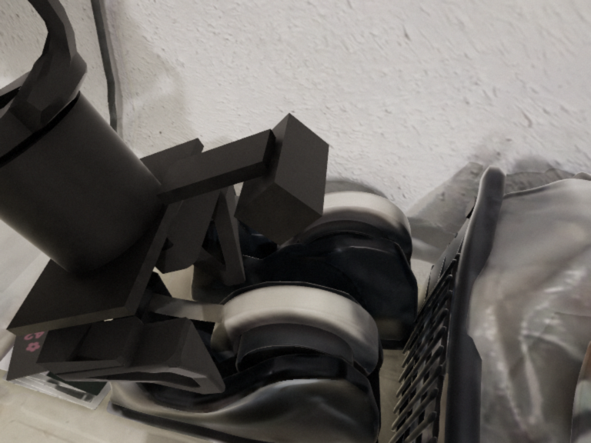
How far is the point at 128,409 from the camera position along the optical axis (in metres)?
0.32

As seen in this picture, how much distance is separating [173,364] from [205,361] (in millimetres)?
33

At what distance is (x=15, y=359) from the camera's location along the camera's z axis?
0.31 metres

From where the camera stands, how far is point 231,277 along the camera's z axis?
28.5 centimetres

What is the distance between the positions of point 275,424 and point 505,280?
175 millimetres

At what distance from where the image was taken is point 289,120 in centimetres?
17.0

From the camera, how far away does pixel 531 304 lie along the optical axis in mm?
215

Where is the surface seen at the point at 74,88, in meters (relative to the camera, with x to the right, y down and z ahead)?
(-0.077, -0.046, 0.151)

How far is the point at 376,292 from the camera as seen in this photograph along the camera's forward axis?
33.5 cm

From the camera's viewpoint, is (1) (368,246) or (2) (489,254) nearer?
(2) (489,254)

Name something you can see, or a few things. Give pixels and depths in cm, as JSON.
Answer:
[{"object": "dark grey cable", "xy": [103, 51], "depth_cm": 34.3}, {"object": "dark grey plastic basket", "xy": [466, 424], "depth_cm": 18.9}]

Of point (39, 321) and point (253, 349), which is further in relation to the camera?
point (253, 349)

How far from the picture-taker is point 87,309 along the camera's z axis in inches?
6.47

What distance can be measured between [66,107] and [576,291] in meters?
0.24

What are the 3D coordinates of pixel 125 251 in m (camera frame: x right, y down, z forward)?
(-0.071, 0.012, 0.181)

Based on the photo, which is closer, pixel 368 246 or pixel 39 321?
pixel 39 321

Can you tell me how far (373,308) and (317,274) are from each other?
52 millimetres

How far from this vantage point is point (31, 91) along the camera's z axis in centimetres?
13.8
